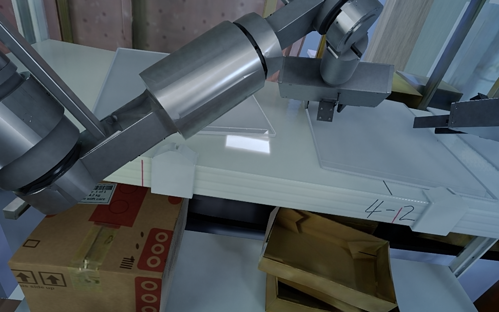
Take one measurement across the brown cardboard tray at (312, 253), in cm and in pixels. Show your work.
Physical span ≈ 38.6 cm
Edge pixels: (265, 234), (393, 281)
Apparent span = √((393 − 265)² + (281 − 234)²) = 136 px
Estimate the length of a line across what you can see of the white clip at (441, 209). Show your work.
Physical span ≈ 7.8 cm
Edge pixels: (433, 233), (449, 188)
Apparent span = √((449 − 433)² + (233 − 188)²) = 48 px
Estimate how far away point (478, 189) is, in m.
0.488
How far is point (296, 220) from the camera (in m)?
1.036
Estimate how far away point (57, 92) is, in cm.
20.8
